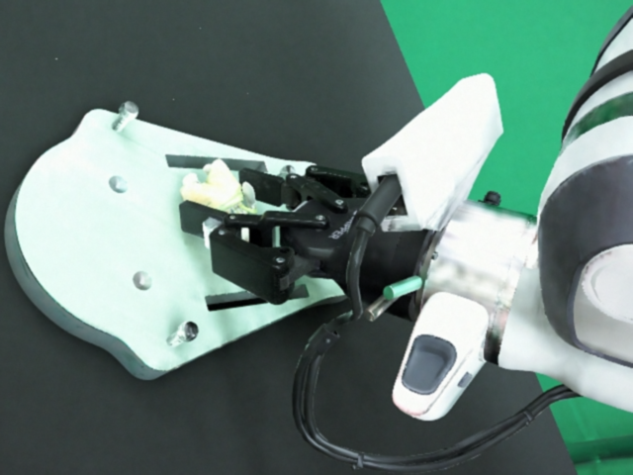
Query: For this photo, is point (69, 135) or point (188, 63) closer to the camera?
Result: point (69, 135)
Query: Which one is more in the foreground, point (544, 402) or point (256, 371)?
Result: point (544, 402)
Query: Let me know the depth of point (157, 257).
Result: 402 millimetres
